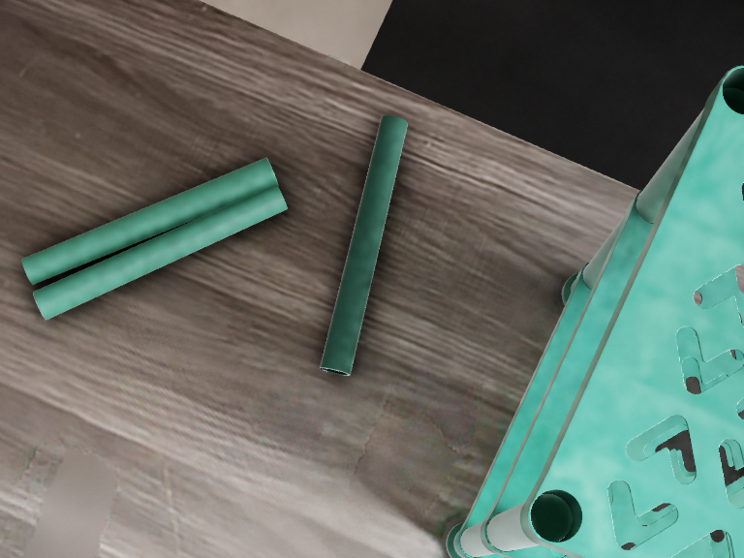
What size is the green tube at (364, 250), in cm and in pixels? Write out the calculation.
Real size ≈ 18.2 cm
Endpoints: (334, 373), (397, 117)
Size in the image = √((397 − 334)² + (373 − 117)²) = 264 px
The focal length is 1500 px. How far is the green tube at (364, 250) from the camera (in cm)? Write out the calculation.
Distance from the camera = focal length × real size / size in the image = 1500 × 18.2 / 264 = 103.4 cm
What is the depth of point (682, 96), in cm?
143.9
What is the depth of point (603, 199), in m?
1.040
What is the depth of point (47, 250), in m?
1.013
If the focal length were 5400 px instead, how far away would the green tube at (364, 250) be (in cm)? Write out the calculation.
Distance from the camera = focal length × real size / size in the image = 5400 × 18.2 / 264 = 372.3 cm
